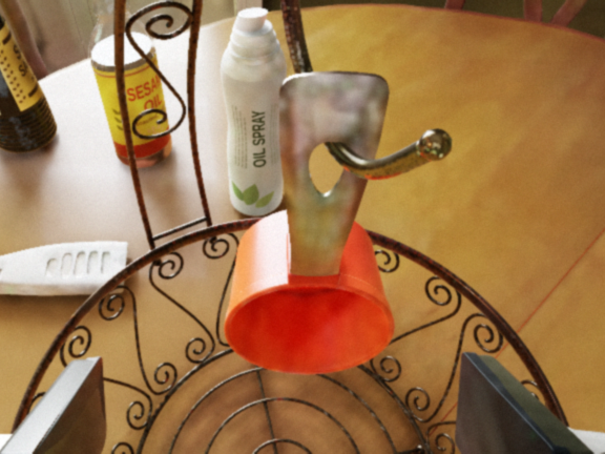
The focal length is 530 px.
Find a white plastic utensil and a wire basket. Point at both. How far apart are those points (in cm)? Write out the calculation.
White plastic utensil: pixel (44, 263), depth ≈ 46.8 cm
Wire basket: pixel (211, 231), depth ≈ 37.2 cm
Difference in the image plane ≈ 15.8 cm
Depth difference = 46.8 − 37.2 = 9.6 cm
Total distance = √(difference in the image plane² + depth difference²) = √(15.8² + 9.6²) = 18.5 cm
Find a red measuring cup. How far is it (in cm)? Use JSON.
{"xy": [346, 316], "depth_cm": 19.7}
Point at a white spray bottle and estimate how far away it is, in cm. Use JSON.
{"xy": [252, 80], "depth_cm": 40.2}
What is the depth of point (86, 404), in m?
0.106
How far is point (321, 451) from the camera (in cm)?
39.1
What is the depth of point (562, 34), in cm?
72.2
